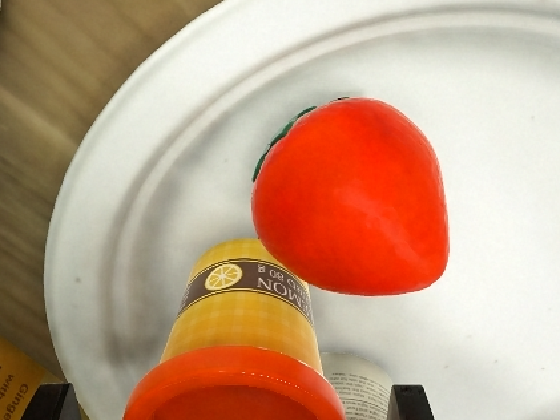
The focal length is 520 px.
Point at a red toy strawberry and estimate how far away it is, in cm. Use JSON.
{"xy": [366, 166], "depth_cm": 10.4}
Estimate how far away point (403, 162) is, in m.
0.11
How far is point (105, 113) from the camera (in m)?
0.12
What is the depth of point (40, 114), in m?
0.14
